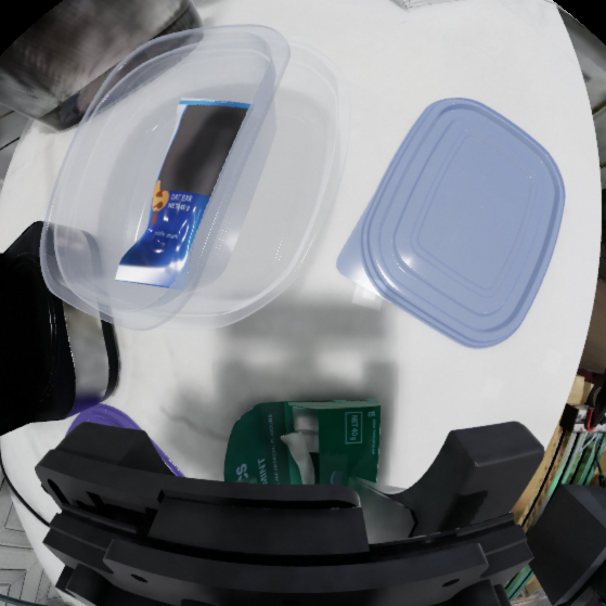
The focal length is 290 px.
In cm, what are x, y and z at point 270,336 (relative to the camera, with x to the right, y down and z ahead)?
(-1.9, 1.9, 16.3)

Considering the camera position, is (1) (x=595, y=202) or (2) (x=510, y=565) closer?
(2) (x=510, y=565)

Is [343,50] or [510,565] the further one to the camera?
[343,50]

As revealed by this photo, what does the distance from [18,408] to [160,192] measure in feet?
0.69

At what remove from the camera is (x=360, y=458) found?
14.3 cm

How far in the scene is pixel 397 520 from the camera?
6.2cm

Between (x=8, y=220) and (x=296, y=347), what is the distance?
1.235ft

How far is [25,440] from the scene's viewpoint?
20.8 cm

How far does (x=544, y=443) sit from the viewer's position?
0.450 ft

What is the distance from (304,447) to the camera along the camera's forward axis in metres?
0.15

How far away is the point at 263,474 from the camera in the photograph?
15.6 cm

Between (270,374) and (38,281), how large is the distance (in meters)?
0.17

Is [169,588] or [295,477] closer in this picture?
[169,588]

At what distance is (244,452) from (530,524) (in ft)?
1.67

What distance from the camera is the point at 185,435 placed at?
0.17m

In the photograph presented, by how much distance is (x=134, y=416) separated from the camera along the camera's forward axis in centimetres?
17.8

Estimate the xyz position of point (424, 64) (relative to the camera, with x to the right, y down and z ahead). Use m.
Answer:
(0.085, -0.179, 0.149)
